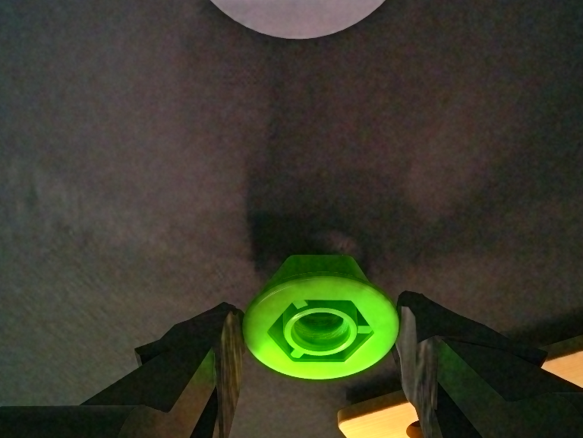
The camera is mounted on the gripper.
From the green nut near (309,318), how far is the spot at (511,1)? 7.9 centimeters.
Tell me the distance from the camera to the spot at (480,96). 11.7 centimeters.
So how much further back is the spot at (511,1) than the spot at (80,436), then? 4.3 centimeters.
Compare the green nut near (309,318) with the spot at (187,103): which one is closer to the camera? The spot at (187,103).
